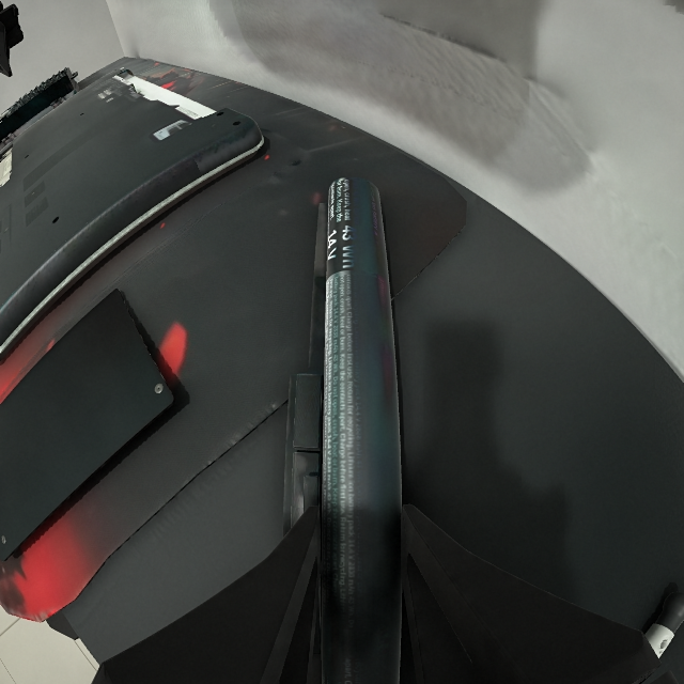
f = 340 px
Looking through the camera, the black cover at (107, 367) is about twelve centimetres away.
In this image, the depth of the black laptop at (52, 220) is roughly fourteen centimetres.
Along the camera's viewing axis, the surface at (156, 603) is nine centimetres out.
The nearer to the camera, of the surface at (175, 639) and the surface at (354, 223), is the surface at (175, 639).
The additional distance from the camera to the surface at (563, 409), beyond the surface at (385, 466), is three centimetres.
The camera sees the surface at (682, 492) at a depth of ten centimetres.
